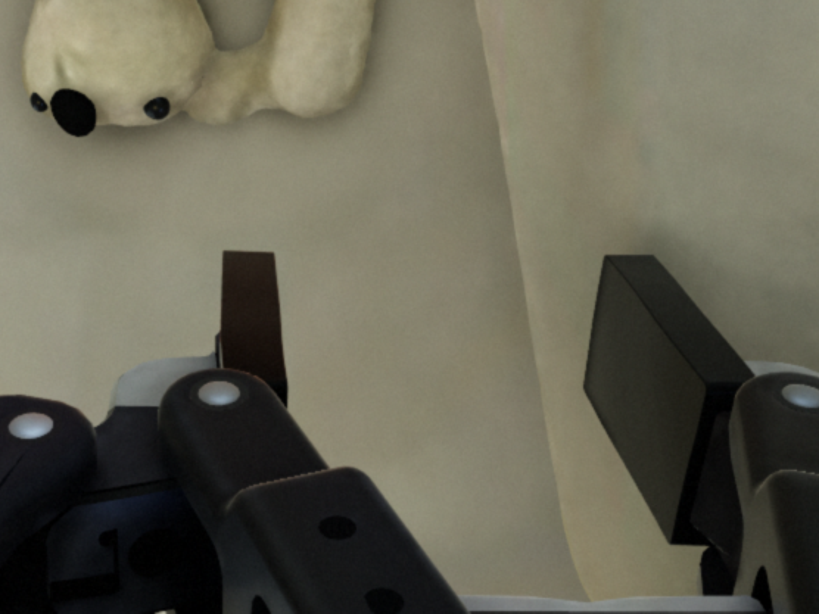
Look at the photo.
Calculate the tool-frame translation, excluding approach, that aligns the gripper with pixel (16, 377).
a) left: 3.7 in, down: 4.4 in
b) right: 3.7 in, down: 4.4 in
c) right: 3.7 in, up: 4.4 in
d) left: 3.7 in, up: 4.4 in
a) left: 3.7 in, down: 4.4 in
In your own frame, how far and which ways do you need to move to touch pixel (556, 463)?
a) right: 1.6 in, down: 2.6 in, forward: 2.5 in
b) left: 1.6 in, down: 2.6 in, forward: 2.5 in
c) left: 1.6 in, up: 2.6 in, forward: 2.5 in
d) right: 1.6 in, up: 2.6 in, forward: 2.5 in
a) right: 1.6 in, down: 2.6 in, forward: 2.5 in
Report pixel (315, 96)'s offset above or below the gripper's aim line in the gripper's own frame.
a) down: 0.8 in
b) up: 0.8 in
a) down: 0.8 in
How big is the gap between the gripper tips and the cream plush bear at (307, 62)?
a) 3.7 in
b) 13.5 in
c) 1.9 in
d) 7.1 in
d) 7.1 in
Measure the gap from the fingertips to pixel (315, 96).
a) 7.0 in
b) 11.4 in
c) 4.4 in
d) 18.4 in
a) 7.0 in
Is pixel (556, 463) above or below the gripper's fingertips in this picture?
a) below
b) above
a) below
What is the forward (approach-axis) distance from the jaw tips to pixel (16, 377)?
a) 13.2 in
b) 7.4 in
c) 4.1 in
b) 7.4 in
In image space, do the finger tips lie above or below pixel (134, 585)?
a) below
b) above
b) above
